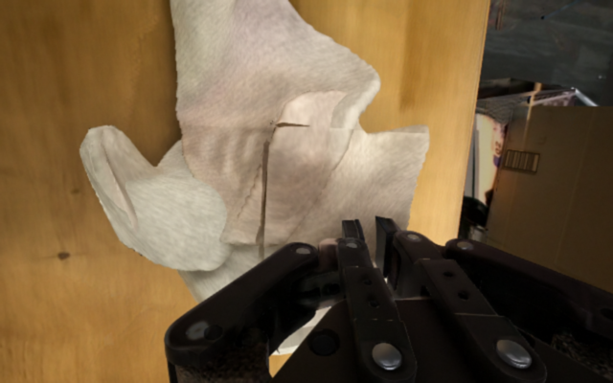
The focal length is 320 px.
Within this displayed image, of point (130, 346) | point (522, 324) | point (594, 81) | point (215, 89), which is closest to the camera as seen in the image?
point (522, 324)

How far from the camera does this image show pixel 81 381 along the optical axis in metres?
0.223

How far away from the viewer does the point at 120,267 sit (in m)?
0.210

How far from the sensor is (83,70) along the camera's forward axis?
177mm

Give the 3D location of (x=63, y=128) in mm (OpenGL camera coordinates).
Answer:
(-136, 35, -182)

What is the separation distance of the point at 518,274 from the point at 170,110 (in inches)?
7.51

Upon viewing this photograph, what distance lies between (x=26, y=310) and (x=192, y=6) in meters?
0.207

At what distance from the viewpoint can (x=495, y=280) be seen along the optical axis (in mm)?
107

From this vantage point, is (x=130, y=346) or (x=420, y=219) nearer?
(x=130, y=346)

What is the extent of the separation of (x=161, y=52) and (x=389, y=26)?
0.147 metres

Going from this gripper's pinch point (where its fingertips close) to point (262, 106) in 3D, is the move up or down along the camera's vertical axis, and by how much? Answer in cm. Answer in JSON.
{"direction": "up", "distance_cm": 6.1}

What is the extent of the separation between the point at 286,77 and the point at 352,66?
0.111ft

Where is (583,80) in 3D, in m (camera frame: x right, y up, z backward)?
(1.218, 0.486, -1.422)

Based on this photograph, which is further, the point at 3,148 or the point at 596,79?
the point at 596,79

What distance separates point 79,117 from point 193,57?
0.247 feet

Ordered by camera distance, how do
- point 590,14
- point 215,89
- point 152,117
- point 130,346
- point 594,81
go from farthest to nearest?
point 594,81 > point 590,14 > point 130,346 > point 152,117 > point 215,89

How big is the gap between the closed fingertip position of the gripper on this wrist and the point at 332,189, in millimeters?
33

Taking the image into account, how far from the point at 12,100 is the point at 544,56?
5.558ft

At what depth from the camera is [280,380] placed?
71mm

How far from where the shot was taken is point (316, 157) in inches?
5.58

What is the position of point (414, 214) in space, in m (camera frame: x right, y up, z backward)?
(0.089, -0.019, -0.266)

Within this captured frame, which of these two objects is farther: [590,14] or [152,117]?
[590,14]

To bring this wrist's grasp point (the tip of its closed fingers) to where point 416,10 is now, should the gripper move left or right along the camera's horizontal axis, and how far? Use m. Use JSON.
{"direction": "right", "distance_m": 0.048}

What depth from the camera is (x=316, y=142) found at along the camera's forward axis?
5.55 inches

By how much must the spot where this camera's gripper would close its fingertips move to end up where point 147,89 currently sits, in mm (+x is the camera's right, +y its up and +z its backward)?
(-120, 77, -19)

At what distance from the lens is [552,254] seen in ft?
1.953

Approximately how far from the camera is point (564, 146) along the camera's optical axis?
0.566m
